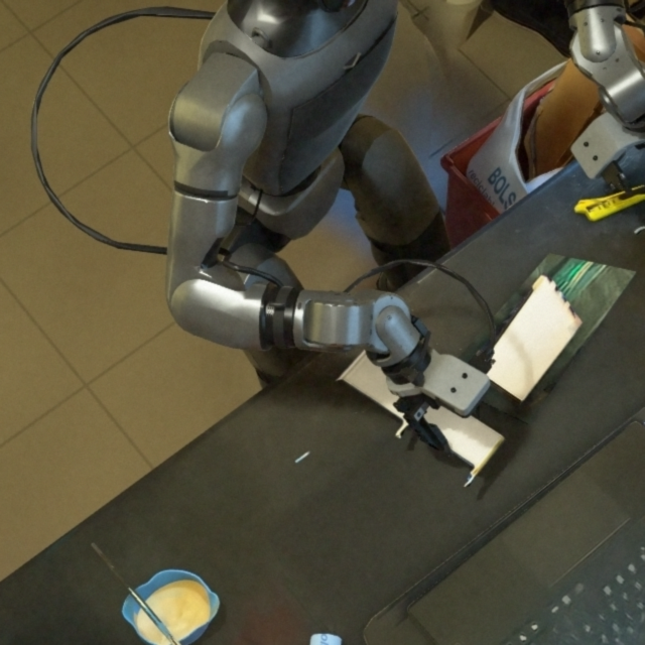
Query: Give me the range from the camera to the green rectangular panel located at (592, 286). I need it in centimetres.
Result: approximately 181 centimeters
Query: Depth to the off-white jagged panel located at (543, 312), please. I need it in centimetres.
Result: approximately 179 centimeters
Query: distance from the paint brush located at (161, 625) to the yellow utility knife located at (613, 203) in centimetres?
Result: approximately 72 centimeters
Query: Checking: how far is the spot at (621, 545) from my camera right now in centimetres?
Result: approximately 164 centimeters
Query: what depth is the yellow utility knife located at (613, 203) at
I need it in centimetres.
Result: approximately 185 centimeters
